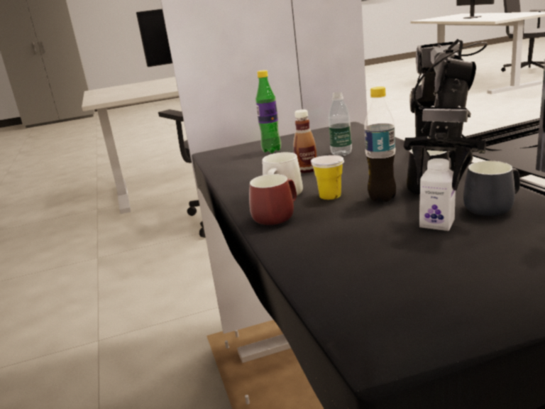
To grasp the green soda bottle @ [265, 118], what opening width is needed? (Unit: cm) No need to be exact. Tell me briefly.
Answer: Close to 6 cm.
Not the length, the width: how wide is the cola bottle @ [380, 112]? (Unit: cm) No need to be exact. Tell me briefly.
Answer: Looks like 6 cm.
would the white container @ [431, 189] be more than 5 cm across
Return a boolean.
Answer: True
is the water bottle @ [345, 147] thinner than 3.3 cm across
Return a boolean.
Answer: False
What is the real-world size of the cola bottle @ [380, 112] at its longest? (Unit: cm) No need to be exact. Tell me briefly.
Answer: It comes to about 24 cm.
